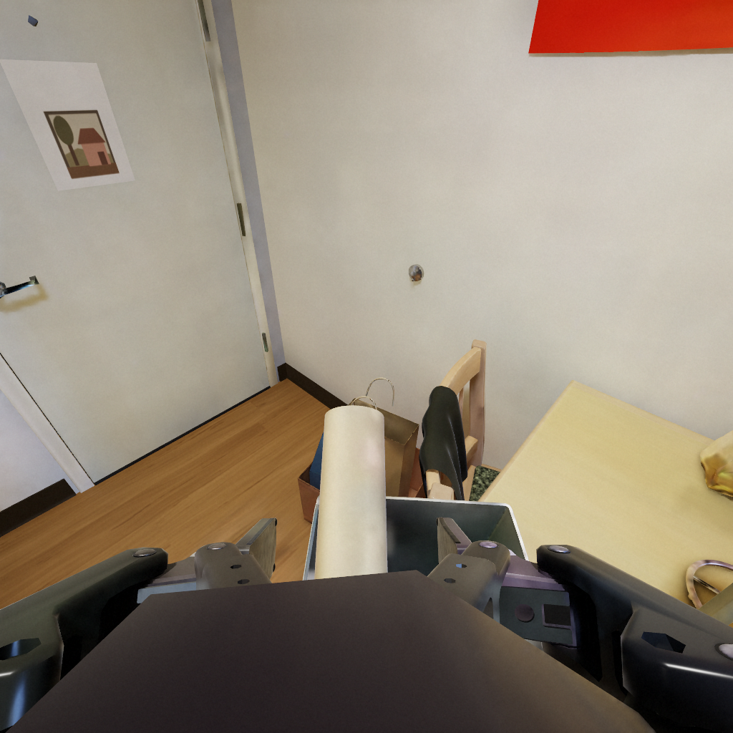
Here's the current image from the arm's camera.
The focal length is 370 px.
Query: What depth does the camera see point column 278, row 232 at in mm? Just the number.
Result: 1580
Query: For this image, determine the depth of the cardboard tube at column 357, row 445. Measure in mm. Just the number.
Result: 254
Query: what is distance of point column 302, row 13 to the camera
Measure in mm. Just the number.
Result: 1043
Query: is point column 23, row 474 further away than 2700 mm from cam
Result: no
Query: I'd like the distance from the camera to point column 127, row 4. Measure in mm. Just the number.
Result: 1024
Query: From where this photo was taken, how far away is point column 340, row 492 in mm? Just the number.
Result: 238
